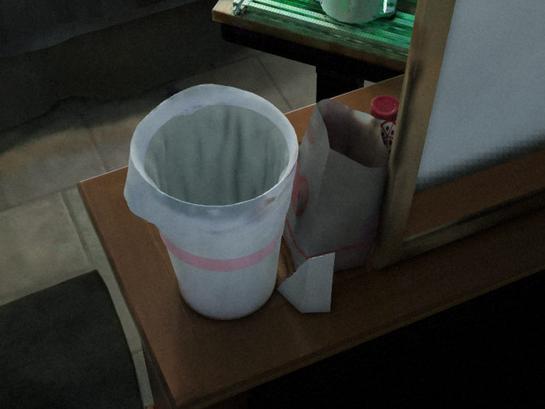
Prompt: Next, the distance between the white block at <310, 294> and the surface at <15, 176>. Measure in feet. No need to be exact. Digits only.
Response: 5

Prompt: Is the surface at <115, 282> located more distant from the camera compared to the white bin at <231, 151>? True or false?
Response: True.

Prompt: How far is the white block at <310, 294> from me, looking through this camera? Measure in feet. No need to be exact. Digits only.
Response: 5

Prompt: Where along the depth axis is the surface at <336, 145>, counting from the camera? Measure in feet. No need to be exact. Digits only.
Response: 5

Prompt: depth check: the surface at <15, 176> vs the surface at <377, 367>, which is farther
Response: surface at <15, 176>

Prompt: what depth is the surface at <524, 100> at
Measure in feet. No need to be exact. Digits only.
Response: 5

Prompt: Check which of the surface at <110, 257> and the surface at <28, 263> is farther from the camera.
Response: surface at <28, 263>

